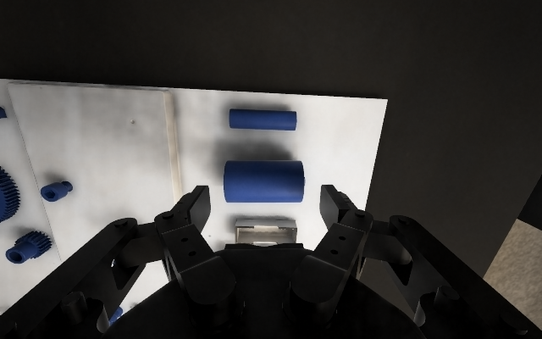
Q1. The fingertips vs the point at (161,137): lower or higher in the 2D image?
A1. lower

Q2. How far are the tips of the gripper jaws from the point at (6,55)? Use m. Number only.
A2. 0.216

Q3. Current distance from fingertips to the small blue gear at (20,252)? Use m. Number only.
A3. 0.212

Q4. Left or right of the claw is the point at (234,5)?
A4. left

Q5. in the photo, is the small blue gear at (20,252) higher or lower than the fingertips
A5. lower

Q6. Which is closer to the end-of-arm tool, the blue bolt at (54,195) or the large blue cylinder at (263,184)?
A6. large blue cylinder

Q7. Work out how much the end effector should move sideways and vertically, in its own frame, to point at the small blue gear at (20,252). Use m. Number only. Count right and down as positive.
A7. [-0.204, 0.057]

